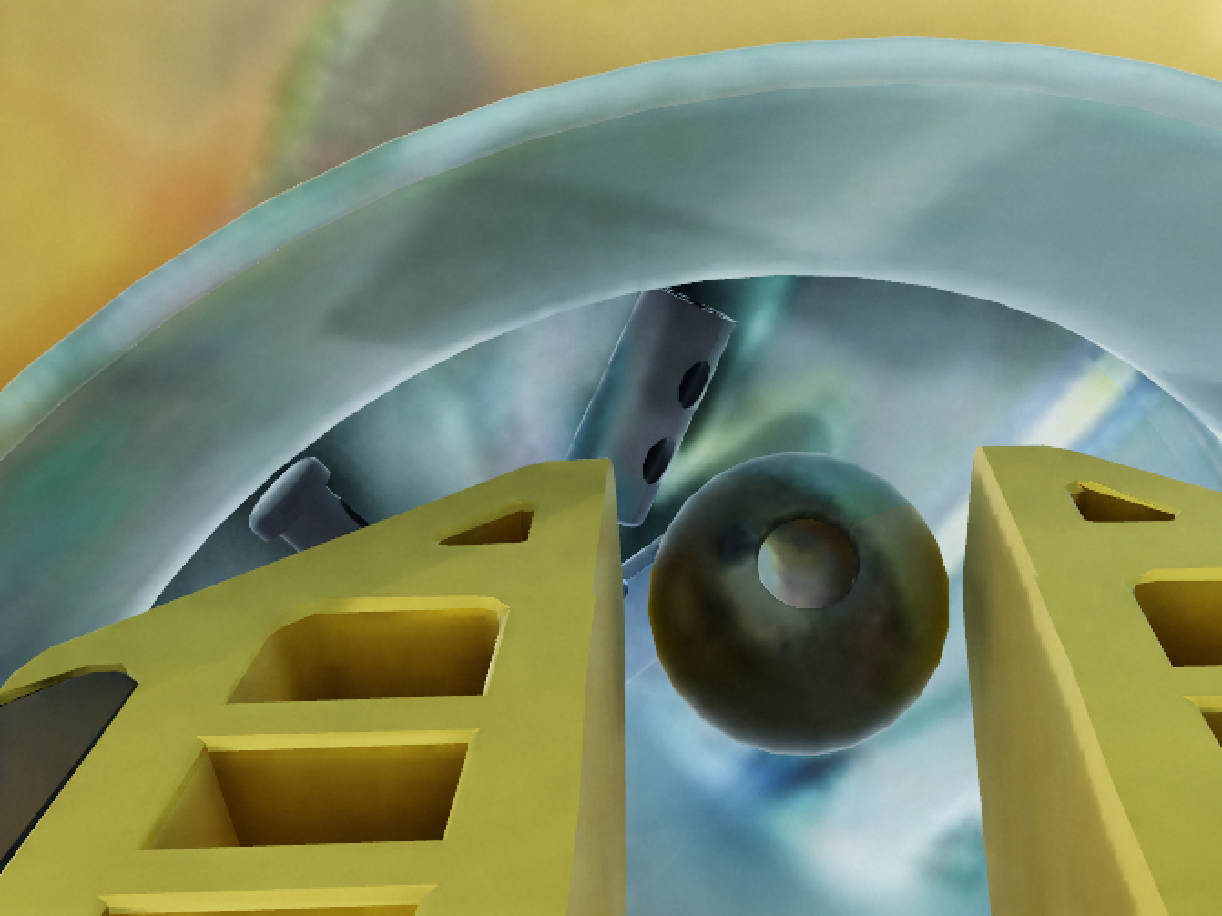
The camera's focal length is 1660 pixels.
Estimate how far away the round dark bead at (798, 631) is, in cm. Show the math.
True size ≈ 1.8 cm
Opposite edges: (798, 452), (798, 755)
Size in the image = 755 - 452 = 303 px
Distance from the camera = focal length * true size / size in the image = 1660 * 1.8 / 303 = 9.9 cm
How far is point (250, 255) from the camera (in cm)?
7.6
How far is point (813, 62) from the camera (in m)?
0.079
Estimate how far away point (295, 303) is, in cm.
8.4
